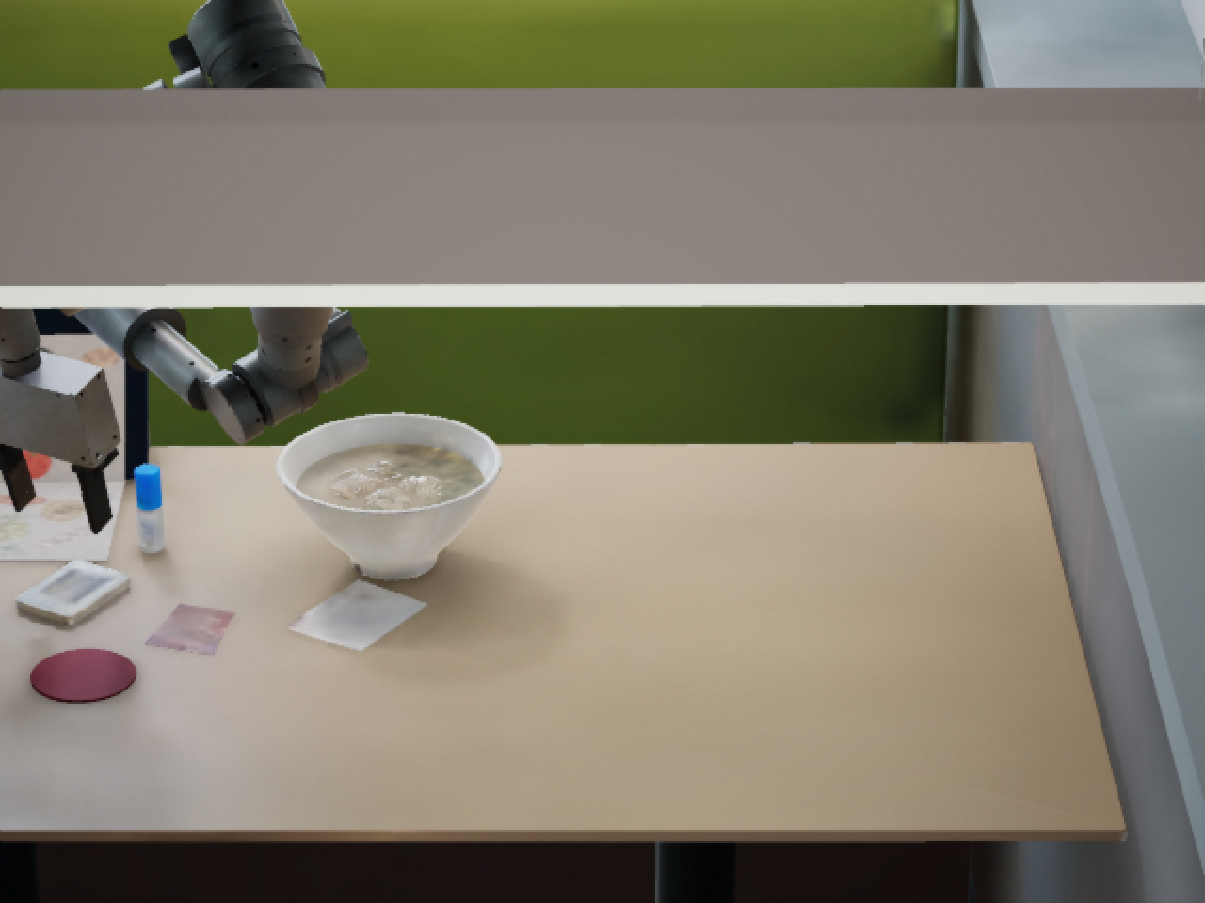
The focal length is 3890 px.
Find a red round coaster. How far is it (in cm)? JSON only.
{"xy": [115, 672], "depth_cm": 343.9}
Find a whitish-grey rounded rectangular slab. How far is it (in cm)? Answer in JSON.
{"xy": [93, 591], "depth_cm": 355.9}
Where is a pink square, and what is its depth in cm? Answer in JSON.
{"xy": [200, 631], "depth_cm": 351.0}
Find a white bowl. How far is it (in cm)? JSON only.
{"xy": [377, 533], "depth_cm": 351.8}
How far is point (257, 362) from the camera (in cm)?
310.0
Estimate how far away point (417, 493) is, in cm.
358.3
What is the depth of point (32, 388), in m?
3.404
